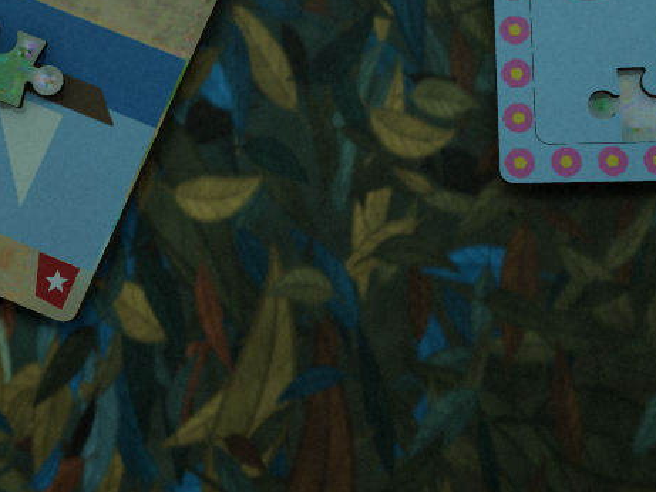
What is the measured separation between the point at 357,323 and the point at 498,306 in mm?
51

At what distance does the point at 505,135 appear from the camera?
0.338m

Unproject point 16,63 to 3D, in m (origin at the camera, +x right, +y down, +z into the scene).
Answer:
(-0.114, -0.067, 0.348)

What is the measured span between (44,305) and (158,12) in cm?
11.5

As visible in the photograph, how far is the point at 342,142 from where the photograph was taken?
0.347m

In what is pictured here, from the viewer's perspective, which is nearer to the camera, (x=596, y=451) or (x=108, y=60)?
(x=596, y=451)

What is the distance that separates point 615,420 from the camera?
32.9 cm

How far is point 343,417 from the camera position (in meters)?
0.334

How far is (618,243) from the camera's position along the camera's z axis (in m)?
0.337

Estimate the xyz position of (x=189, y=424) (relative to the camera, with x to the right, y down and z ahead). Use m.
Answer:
(-0.049, 0.063, 0.335)

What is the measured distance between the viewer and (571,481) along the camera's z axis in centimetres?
32.7

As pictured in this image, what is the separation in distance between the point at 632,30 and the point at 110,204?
0.200 metres

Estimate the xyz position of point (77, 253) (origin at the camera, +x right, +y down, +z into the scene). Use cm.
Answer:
(-9.0, 0.3, 34.0)

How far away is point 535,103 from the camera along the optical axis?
1.112ft

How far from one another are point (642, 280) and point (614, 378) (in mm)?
37

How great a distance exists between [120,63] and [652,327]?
0.708 ft

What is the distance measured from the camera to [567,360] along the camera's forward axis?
332mm

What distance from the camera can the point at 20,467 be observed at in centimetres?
33.7

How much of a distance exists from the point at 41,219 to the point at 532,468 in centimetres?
19.6
